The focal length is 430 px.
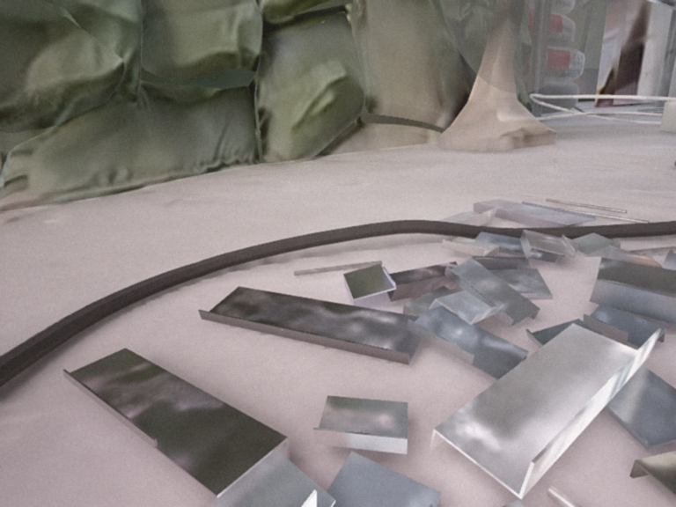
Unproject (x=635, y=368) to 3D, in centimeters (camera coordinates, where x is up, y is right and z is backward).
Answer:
(-2.4, 6.1, -8.8)

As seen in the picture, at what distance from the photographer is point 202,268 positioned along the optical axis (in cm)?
17.1

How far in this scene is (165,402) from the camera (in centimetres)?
8.8

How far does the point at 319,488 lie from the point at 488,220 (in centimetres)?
18.8

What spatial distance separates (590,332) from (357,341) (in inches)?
2.23

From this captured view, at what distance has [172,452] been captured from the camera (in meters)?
0.074

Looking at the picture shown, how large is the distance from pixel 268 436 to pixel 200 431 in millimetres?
13

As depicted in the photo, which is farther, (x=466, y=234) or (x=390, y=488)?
(x=466, y=234)

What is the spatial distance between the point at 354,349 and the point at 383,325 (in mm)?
13

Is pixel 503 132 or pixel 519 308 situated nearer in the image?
pixel 519 308

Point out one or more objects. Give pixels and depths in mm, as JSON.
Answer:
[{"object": "metal scrap", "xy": [192, 423], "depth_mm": 81}]

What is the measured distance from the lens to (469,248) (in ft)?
0.565

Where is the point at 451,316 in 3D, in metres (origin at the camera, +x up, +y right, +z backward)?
(-0.017, 0.030, -0.115)

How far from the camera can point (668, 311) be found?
0.366ft

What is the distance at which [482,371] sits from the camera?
0.325 ft

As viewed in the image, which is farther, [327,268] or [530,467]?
[327,268]

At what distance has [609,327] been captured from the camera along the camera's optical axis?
0.371 feet

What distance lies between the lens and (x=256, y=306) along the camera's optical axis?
137 millimetres
